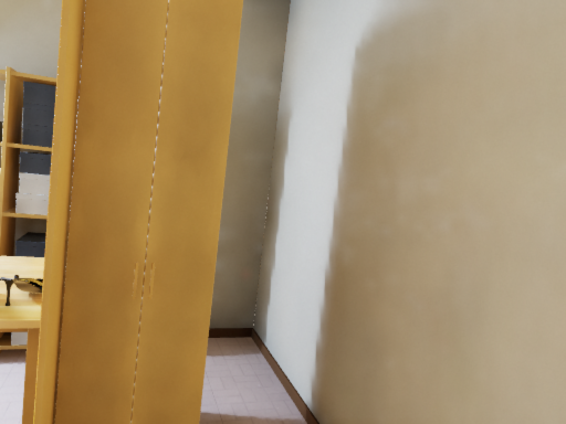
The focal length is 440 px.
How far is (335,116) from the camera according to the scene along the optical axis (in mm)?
2282

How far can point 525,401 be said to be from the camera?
3.603ft

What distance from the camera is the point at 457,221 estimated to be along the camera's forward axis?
4.520 feet

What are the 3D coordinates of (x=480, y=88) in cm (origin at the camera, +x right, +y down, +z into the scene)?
(60.2, -37.6, 132.9)

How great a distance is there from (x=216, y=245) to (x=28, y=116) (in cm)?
172.8

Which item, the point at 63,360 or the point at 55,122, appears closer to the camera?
the point at 55,122

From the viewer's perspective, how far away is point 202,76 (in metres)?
1.301

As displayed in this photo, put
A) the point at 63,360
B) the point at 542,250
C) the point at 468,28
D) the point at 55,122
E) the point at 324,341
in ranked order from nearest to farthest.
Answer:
1. the point at 55,122
2. the point at 542,250
3. the point at 63,360
4. the point at 468,28
5. the point at 324,341

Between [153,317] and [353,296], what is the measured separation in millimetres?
945

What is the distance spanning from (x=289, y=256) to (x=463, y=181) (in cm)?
154.0

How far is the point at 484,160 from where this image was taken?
1.290 meters

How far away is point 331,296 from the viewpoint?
2.163 meters

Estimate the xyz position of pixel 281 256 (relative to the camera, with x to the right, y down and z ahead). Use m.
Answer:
(-0.011, 0.298, 2.897)

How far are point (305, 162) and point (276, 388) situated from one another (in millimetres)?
1366

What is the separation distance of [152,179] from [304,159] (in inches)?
57.72

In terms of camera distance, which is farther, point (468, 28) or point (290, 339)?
point (290, 339)

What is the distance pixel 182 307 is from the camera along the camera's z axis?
1367mm

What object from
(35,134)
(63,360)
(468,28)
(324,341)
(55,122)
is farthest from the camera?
(35,134)

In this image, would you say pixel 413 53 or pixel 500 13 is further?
pixel 413 53

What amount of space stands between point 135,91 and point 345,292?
1279 millimetres

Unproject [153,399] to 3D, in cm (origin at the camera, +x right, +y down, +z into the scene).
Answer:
(-40.9, 59.0, 137.2)

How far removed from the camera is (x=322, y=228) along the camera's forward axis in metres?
2.326

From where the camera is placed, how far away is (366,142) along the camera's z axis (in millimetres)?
1955
